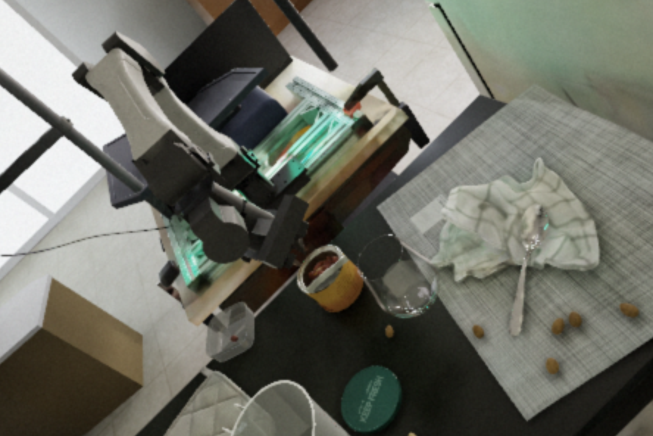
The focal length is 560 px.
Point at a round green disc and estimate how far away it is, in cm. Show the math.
Position in the image: (369, 385)
Opposite edges: (347, 424), (395, 376)
Size in the image = √((395 − 347)² + (424 − 376)²) = 68 px
Physical size ≈ 8.8 cm
Distance = focal length × physical size / size in the image = 560 × 8.8 / 68 = 72.5 cm
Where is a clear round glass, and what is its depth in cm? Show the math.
Position in the image: (408, 282)
Opposite edges: (366, 244), (429, 307)
Size in the image = √((429 − 366)² + (307 − 244)²) = 89 px
Physical size ≈ 11.5 cm
Distance = focal length × physical size / size in the image = 560 × 11.5 / 89 = 72.4 cm
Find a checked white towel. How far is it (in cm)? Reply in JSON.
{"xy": [494, 209], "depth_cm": 74.2}
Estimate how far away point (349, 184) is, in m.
1.16
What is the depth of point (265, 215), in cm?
75.7
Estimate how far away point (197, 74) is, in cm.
148.8
